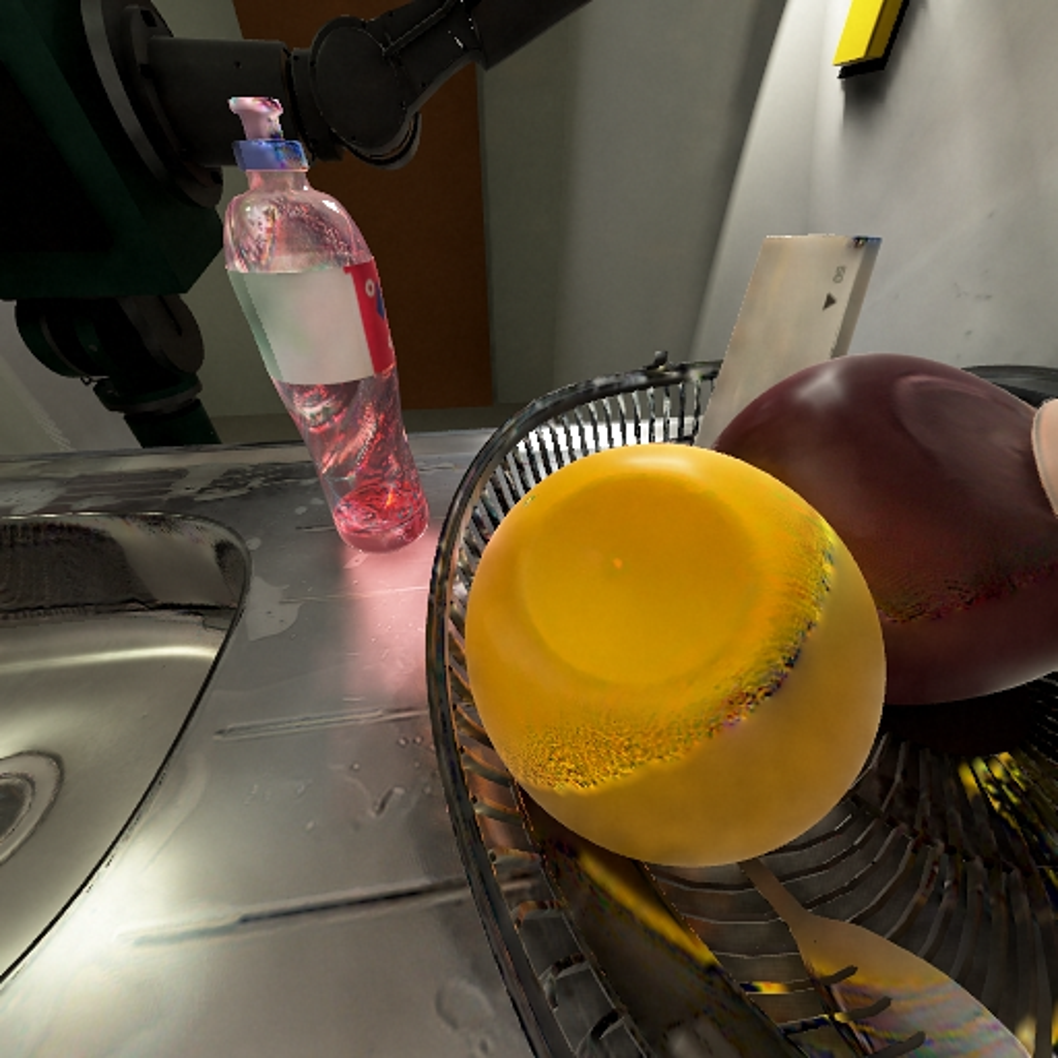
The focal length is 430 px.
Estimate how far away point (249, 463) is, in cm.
38.1
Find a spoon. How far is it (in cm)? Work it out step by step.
Location: (937, 1017)
Edge pixels: (838, 1033), (892, 944)
Size in pixels = √((892 - 838)² + (1033 - 944)²) = 104 px
Real size ≈ 3.3 cm
Depth = focal length · real size / size in pixels = 430 · 3.3 / 104 = 13.6 cm
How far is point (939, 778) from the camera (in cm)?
18.6
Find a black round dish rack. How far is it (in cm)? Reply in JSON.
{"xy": [672, 974], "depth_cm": 12.8}
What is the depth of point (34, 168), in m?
0.395
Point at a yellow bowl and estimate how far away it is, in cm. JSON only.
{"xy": [736, 676], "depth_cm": 9.4}
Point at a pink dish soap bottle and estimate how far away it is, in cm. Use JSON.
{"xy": [284, 279], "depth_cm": 17.5}
